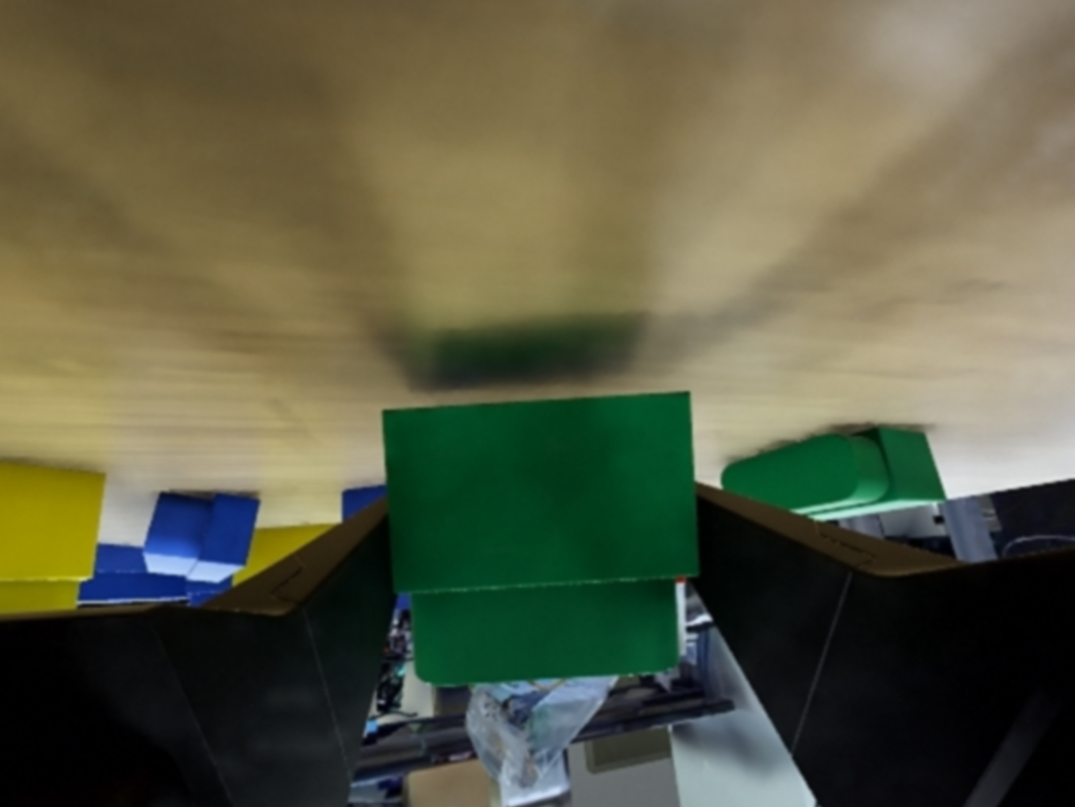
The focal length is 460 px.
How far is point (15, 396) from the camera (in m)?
0.108
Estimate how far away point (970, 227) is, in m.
0.077
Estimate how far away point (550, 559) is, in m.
0.093
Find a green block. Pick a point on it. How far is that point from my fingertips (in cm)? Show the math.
Where the fingertips would meet: pixel (527, 507), depth ~ 11.2 cm
Green block: pixel (526, 563), depth ~ 9.3 cm
Forward = object depth - fingertip depth = 9.3 - 11.2 = -1.9 cm
Right of the fingertips ~ -0.2 cm
Down from the fingertips ~ 1.0 cm
Straight-line distance = sqrt(forward**2 + right**2 + down**2) = sqrt((-1.9)**2 + (-0.2)**2 + 1.0**2) = 2.2 cm
